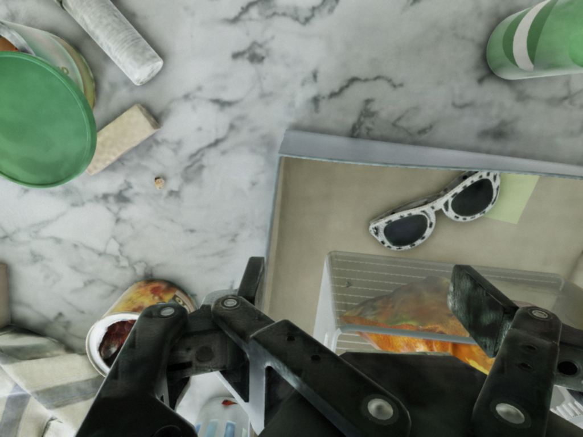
the whitish cylinder at x=116, y=43 z distance from camera:
25.0 centimetres
nearer item, the point at x=558, y=359 vs the point at x=336, y=219:
The point at x=558, y=359
straight-line distance the sunglasses at x=458, y=204 to the whitish cylinder at x=116, y=43:
30.4 centimetres
depth at the point at x=427, y=210:
29.6 centimetres
the point at x=311, y=383-the wooden block at x=136, y=130 closer to camera:
The point at x=311, y=383
